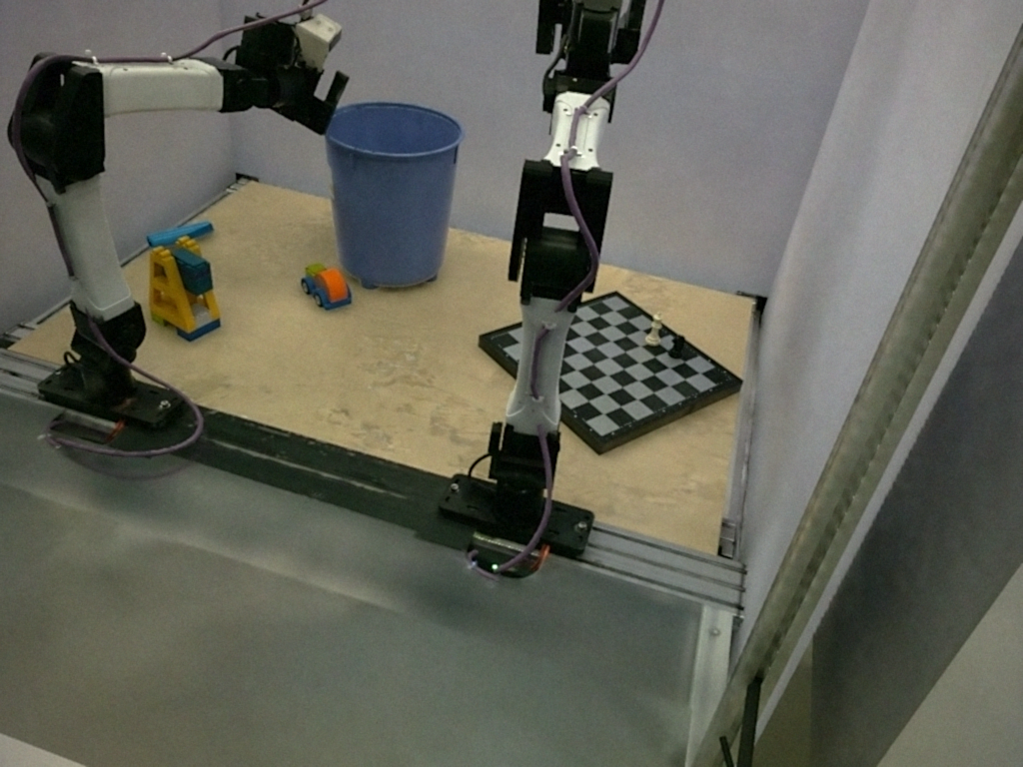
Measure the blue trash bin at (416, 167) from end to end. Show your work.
Physical size ≈ 34.1 cm
Edges: (394, 101), (394, 286)
Apparent size = 286 - 101 = 185 px
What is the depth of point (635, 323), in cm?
148.1
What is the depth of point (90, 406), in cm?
116.8
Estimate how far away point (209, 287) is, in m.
1.31
